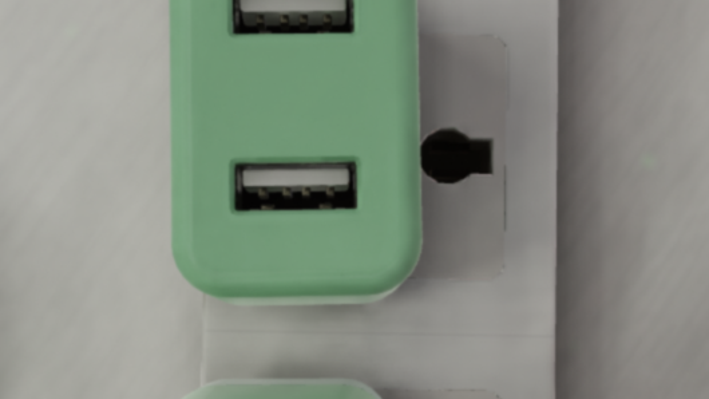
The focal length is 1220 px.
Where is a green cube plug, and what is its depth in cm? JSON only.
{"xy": [307, 137], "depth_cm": 12.4}
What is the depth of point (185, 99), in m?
0.124
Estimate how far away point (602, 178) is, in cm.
20.3
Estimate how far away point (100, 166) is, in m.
0.201
